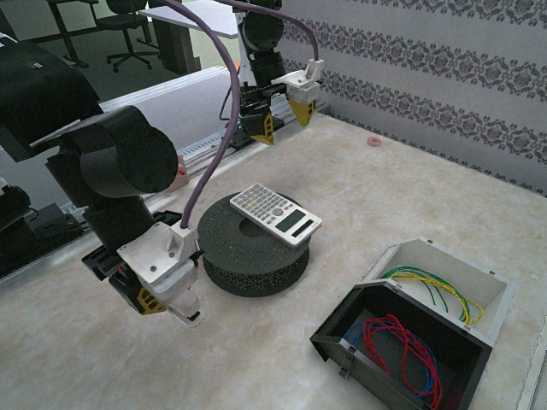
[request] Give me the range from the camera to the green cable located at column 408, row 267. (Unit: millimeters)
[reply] about 534 mm
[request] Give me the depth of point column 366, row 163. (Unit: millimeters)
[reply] about 800 mm
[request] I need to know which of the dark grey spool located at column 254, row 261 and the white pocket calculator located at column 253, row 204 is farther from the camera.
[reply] the white pocket calculator
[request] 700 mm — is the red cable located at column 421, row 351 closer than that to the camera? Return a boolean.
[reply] true
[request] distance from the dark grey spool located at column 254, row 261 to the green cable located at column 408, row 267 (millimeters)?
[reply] about 267 mm
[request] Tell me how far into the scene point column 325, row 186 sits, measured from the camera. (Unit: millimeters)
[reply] about 731 mm
